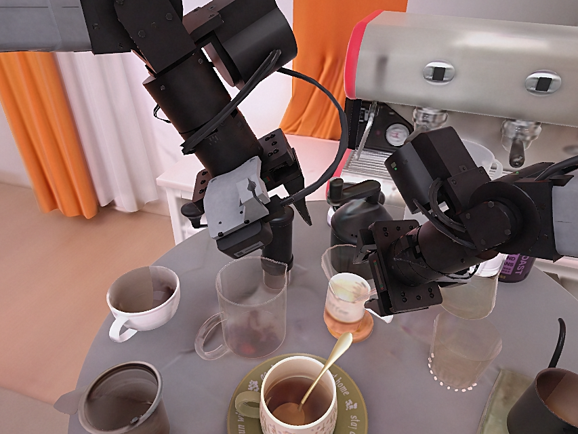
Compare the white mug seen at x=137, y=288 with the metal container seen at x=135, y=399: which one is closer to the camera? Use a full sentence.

Weighing the white mug seen at x=137, y=288 against the metal container seen at x=135, y=399 for camera distance, the nearer is the metal container.

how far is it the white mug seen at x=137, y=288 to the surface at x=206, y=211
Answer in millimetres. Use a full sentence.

As the crow flies, the white mug seen at x=137, y=288 to the surface at x=206, y=211 is 370mm.

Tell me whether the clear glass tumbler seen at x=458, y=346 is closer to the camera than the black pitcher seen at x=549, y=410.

nope

